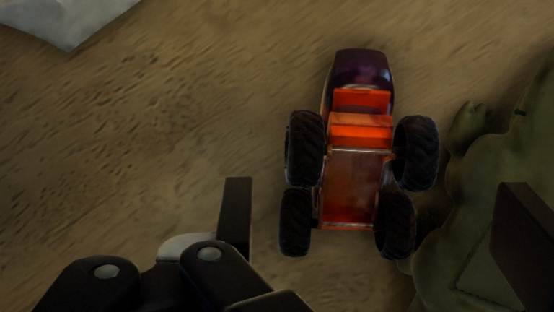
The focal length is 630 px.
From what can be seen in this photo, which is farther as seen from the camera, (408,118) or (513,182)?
(408,118)

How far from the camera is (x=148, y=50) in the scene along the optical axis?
250 mm

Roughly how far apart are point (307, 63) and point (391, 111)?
0.04m

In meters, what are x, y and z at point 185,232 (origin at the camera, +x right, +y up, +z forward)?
(-0.041, -0.034, 0.282)

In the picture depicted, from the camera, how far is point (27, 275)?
0.29m

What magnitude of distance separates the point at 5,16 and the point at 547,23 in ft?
0.70

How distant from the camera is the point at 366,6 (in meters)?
0.25

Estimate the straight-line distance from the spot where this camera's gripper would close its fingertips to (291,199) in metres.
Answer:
0.08

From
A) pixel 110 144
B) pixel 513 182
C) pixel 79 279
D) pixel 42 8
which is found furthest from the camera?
pixel 110 144

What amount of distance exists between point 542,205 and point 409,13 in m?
0.12

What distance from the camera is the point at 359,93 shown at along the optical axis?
0.746 feet

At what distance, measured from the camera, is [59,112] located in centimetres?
25.9

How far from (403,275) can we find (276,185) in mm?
76

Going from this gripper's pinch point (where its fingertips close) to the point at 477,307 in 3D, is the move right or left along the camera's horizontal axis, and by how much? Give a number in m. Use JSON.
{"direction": "right", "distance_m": 0.049}

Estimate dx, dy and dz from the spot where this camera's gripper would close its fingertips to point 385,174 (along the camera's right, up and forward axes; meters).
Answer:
(0.017, 0.005, 0.075)

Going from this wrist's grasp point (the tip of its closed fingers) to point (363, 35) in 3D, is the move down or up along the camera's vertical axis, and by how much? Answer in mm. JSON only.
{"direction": "up", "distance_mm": 60}

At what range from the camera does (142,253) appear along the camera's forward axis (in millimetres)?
285

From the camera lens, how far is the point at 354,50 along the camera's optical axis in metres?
0.24

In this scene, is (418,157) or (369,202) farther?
(369,202)

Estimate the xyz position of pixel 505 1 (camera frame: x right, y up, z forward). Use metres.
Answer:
(0.090, 0.061, 0.247)

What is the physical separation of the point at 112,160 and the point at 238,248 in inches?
6.11

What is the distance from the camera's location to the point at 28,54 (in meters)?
0.25

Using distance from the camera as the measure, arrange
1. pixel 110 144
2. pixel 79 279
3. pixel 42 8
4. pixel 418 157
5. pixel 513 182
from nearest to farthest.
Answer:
pixel 79 279, pixel 513 182, pixel 418 157, pixel 42 8, pixel 110 144

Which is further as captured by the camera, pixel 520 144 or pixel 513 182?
pixel 520 144

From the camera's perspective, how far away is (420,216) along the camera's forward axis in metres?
0.28

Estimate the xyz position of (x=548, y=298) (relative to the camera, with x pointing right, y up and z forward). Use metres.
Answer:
(0.058, -0.030, 0.133)

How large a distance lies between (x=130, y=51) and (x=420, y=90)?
11.9 cm
